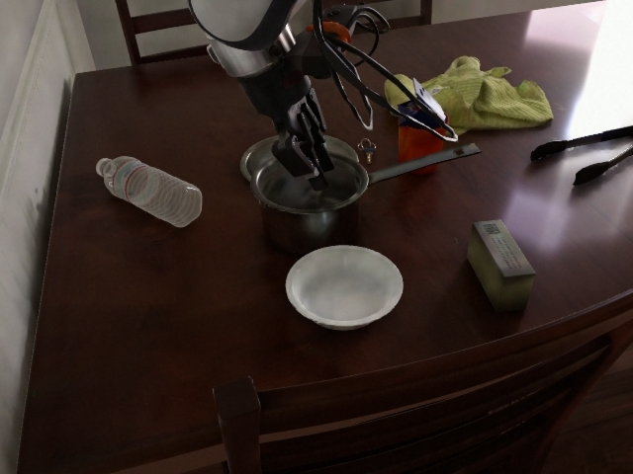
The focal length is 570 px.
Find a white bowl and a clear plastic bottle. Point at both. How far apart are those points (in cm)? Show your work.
White bowl: at (334, 290), depth ≈ 70.1 cm
Clear plastic bottle: at (118, 177), depth ≈ 83.1 cm
Difference in the image plane ≈ 34.4 cm
Depth difference = 83.1 - 70.1 = 13.0 cm
Distance = √(difference in the image plane² + depth difference²) = √(34.4² + 13.0²) = 36.8 cm
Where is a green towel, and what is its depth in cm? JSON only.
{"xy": [479, 105], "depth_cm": 101.7}
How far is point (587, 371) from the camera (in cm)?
61.0
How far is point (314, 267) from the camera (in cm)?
70.9
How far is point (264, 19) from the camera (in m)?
0.474
